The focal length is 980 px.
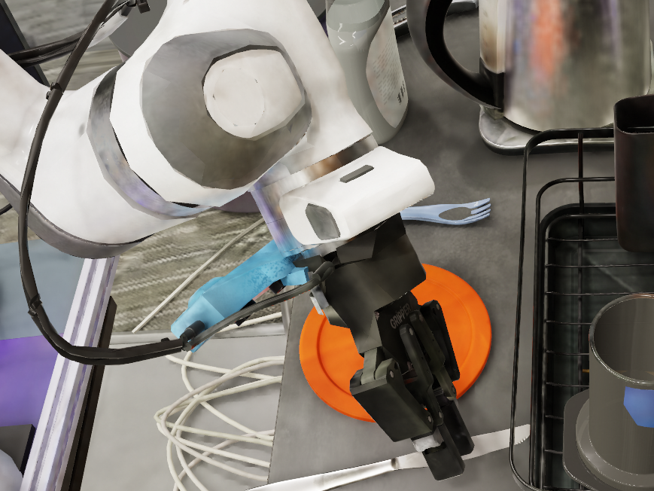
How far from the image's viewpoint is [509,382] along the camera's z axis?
0.755 meters

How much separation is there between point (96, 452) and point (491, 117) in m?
1.201

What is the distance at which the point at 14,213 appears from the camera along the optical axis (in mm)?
2329

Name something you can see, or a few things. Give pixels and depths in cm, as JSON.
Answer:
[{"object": "grey cup", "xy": [618, 434], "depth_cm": 58.4}]

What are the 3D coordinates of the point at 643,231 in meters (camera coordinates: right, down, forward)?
(0.237, -0.010, 0.726)

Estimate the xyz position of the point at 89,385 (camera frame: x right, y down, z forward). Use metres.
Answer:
(-0.234, 0.138, 0.976)

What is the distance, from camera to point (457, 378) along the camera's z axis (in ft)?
2.229

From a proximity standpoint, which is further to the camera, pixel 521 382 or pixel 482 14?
pixel 482 14

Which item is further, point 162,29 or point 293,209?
point 293,209

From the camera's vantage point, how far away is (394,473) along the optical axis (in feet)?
2.377

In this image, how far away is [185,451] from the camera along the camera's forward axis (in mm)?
1802

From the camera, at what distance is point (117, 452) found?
72.07 inches

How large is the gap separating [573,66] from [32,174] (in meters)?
0.496

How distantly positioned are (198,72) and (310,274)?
0.533ft

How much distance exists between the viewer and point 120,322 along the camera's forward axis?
6.689 feet

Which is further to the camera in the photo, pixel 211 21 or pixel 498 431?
pixel 498 431

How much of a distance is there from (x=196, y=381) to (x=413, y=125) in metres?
1.063

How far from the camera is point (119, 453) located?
1828mm
